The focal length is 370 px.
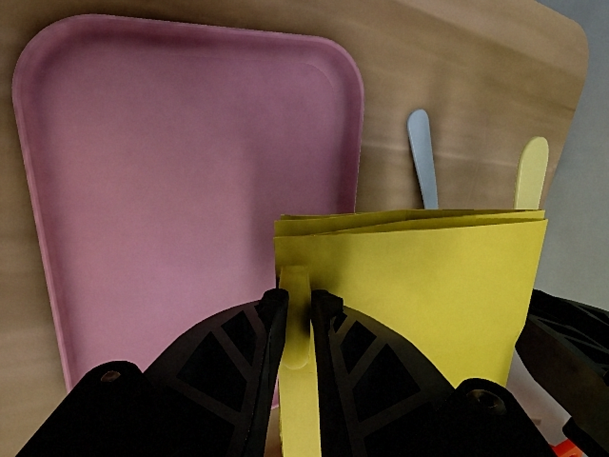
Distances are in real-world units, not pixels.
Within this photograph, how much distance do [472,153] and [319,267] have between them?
0.246 meters

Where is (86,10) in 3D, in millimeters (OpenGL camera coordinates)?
(-94, 94, -160)

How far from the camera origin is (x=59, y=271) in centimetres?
17.7

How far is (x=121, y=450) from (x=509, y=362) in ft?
0.515

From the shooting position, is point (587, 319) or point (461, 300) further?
point (587, 319)

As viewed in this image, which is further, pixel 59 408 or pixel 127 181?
pixel 127 181

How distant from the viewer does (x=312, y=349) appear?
0.124 metres

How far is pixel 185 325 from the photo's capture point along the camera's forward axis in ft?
0.729

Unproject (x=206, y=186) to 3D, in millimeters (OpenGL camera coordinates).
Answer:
(-54, 23, -204)

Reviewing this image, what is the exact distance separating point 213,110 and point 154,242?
0.251ft

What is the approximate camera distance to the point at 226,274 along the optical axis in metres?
0.226

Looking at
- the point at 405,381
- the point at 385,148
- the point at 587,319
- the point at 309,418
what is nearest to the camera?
the point at 405,381

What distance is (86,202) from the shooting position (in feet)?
0.583

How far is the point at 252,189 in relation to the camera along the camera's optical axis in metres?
0.218

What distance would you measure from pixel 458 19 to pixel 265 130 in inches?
6.53

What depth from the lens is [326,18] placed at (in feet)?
0.699

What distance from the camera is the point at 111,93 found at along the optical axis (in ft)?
0.557
